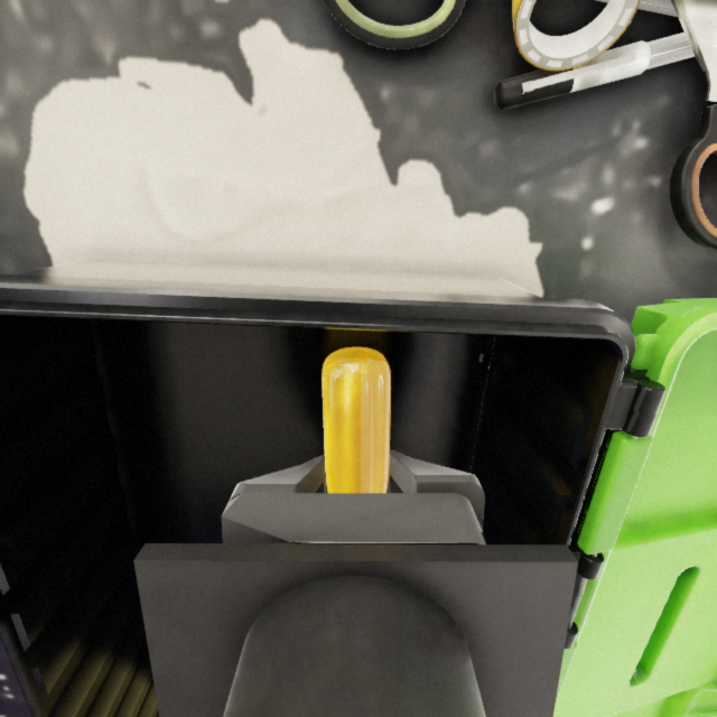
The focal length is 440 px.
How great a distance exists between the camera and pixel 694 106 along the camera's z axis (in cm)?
16.4

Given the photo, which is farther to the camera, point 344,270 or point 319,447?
point 319,447

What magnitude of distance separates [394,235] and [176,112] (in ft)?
0.304

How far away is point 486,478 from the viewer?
204 millimetres

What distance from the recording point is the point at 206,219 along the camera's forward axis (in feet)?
0.578

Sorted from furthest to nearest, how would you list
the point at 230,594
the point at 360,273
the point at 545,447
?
the point at 360,273 → the point at 545,447 → the point at 230,594

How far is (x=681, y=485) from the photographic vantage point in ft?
0.666

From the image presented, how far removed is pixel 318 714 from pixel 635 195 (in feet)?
0.654

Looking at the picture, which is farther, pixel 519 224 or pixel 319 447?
pixel 319 447

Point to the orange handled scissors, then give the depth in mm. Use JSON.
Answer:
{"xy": [682, 180], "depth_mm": 158}

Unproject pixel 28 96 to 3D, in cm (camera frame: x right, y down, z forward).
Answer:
(-11.9, -9.4, 15.8)

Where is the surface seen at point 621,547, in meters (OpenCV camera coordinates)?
(0.116, 0.084, 0.195)

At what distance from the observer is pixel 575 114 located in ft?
0.539

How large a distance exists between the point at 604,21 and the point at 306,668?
196 millimetres

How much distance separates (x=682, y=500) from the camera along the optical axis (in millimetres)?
208

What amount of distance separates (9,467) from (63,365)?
0.137 ft

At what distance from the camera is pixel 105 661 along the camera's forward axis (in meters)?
0.219

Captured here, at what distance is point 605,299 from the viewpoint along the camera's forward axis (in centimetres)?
19.3

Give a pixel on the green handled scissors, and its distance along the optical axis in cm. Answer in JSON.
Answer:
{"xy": [380, 39], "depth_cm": 14.7}
